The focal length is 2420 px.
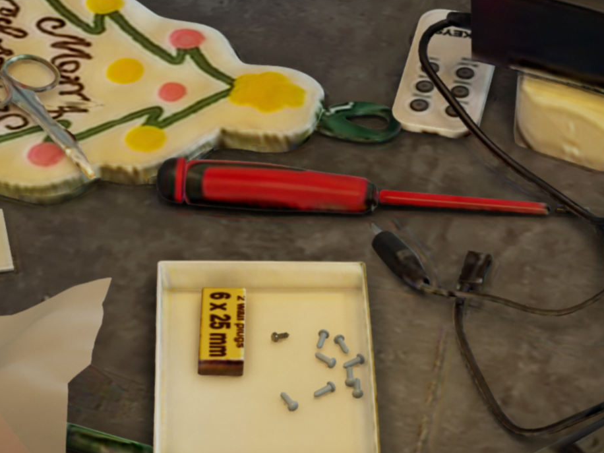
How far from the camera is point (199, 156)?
1.00m

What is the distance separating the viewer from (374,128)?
102.0cm

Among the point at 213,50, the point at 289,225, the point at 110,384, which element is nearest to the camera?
the point at 110,384

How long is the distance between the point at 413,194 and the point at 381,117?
0.199 feet

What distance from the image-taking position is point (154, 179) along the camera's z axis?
3.264ft

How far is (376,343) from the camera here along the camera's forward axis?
3.052 ft

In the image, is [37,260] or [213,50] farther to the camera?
[213,50]

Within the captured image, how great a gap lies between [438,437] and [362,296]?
0.255 ft

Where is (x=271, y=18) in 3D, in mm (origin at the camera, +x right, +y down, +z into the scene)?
(-14, -93, 1082)

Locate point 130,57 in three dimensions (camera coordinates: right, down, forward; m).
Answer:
(-0.074, -0.073, 1.040)

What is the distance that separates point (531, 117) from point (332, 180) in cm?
9.2

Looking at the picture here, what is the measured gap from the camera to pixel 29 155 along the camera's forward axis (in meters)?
0.99

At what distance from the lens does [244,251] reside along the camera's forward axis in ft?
3.17

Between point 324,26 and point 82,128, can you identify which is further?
point 324,26

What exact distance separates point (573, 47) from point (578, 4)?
2.0 cm

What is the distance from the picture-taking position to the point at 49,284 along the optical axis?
3.122 feet

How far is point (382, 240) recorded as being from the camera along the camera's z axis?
0.97m
